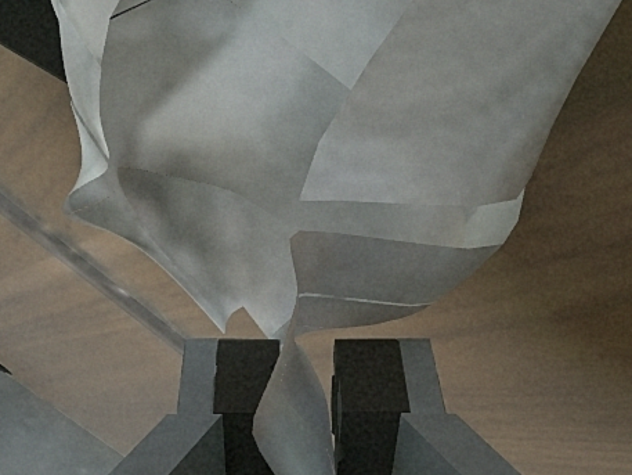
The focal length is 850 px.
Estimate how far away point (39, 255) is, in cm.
32.2
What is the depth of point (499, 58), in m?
0.086
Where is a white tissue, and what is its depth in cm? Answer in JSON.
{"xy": [461, 24], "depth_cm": 8.6}
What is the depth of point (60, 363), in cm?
43.4
